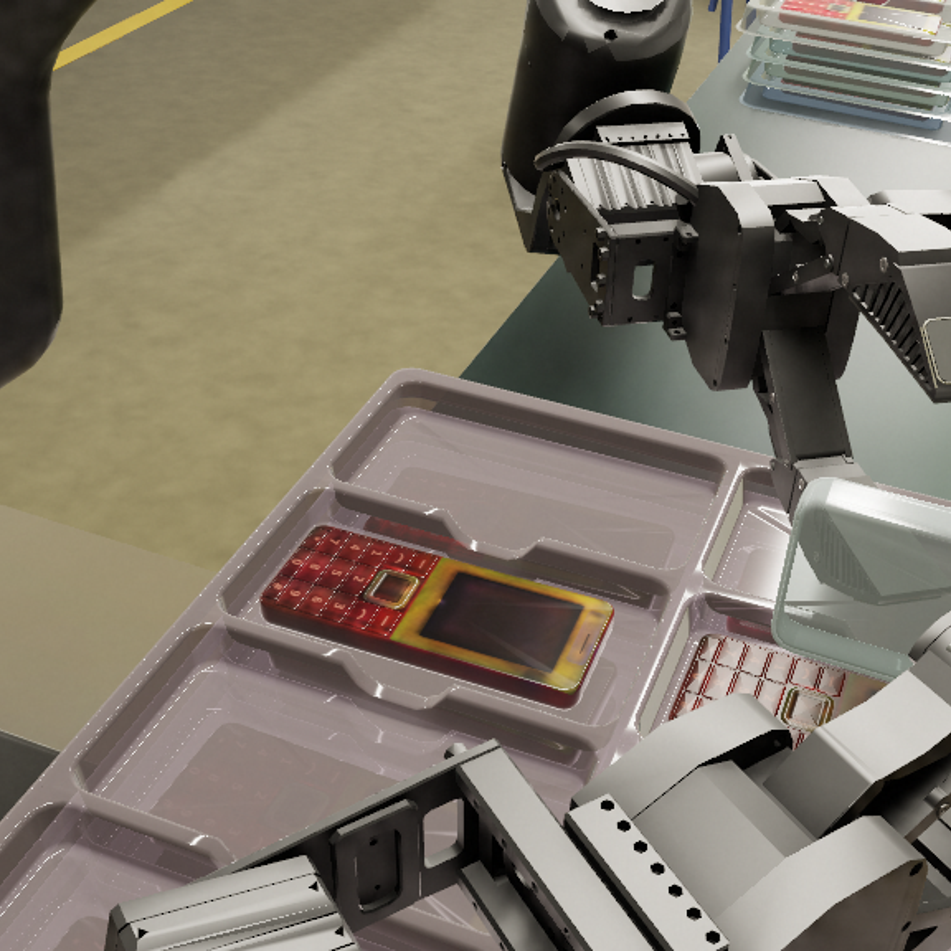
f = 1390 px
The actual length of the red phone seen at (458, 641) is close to 0.13 m.
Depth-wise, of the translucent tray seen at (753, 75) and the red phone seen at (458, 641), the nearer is the red phone.
